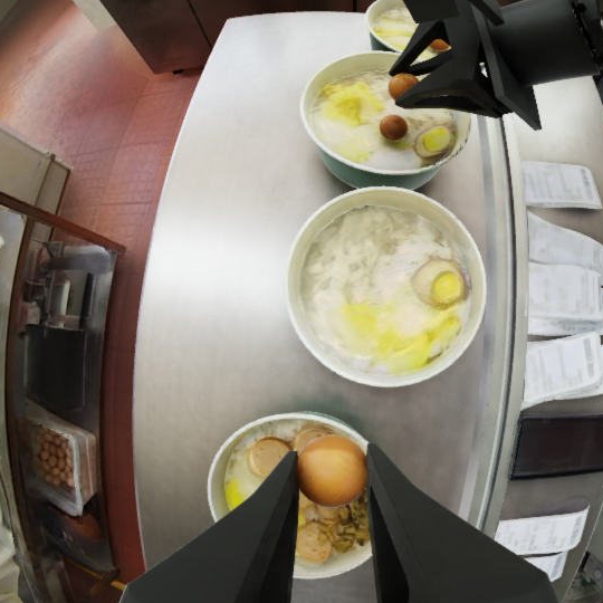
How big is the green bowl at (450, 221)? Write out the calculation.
Physical span ≈ 16.5 cm
Edges: (313, 214), (457, 358)
Span in pixels = √((457 - 313)² + (358 - 214)²) = 204 px
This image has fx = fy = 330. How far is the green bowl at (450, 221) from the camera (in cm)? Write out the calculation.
Distance = focal length · physical span / span in pixels = 330 · 16.5 / 204 = 26.7 cm
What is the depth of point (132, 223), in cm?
111.5
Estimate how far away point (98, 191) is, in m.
1.128
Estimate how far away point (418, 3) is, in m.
0.090
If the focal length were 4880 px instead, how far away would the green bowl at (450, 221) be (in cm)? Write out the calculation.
Distance = focal length · physical span / span in pixels = 4880 · 16.5 / 204 = 394.7 cm
